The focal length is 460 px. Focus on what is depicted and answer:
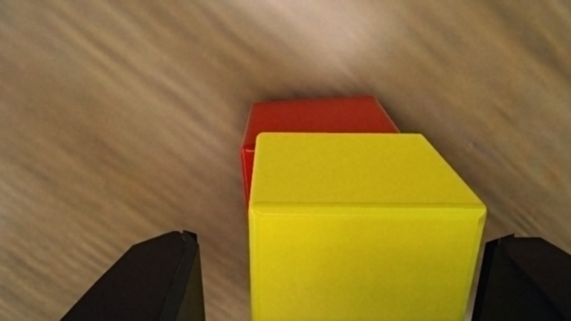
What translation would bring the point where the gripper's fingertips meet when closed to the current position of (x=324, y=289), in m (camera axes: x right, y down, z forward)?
(-0.005, -0.007, -0.026)

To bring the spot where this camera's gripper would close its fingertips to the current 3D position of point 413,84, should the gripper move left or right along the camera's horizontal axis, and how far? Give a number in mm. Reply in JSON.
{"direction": "right", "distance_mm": 21}

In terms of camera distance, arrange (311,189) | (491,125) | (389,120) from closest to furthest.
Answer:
(311,189) → (389,120) → (491,125)

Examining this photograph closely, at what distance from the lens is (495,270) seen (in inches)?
3.04

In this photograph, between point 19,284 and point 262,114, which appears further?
point 19,284

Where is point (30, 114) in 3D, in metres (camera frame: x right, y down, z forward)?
(-0.063, -0.012, 0.114)

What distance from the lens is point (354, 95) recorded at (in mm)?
112

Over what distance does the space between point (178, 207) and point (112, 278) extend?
0.184 ft

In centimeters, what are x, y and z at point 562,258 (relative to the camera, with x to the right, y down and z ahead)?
(4.4, 1.6, 7.4)

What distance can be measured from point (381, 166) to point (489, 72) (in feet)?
0.194

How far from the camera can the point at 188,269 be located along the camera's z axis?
71 mm

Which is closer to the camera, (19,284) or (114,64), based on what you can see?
(114,64)

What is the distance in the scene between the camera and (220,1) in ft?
0.340

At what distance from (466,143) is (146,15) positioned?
8.4 centimetres

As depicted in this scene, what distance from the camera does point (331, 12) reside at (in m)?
0.105

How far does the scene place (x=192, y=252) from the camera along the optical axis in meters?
0.076

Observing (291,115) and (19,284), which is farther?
(19,284)

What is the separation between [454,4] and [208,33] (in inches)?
2.23

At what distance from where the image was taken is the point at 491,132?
11.6 centimetres

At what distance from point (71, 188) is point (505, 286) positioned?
10.5cm

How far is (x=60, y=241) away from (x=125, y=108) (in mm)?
45

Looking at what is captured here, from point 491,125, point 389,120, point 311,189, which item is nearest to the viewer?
point 311,189

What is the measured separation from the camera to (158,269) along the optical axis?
7.0 centimetres

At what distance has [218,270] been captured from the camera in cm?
13.2

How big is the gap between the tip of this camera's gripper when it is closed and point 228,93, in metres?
0.053

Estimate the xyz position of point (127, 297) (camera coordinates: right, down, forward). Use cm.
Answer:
(-2.2, 1.9, 6.4)

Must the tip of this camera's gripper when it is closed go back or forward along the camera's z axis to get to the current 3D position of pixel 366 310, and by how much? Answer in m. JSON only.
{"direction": "back", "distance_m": 0.025}
